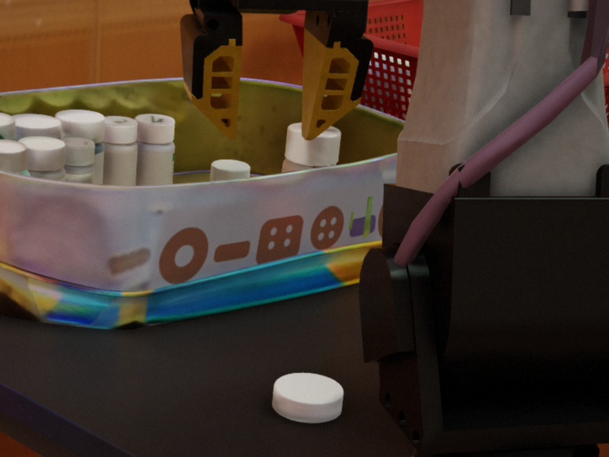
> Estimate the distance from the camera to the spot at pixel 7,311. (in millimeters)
720 mm
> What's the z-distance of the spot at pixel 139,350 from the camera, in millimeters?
697 mm
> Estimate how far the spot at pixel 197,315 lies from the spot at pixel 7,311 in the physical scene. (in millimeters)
100 mm
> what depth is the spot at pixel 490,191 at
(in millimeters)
440 mm
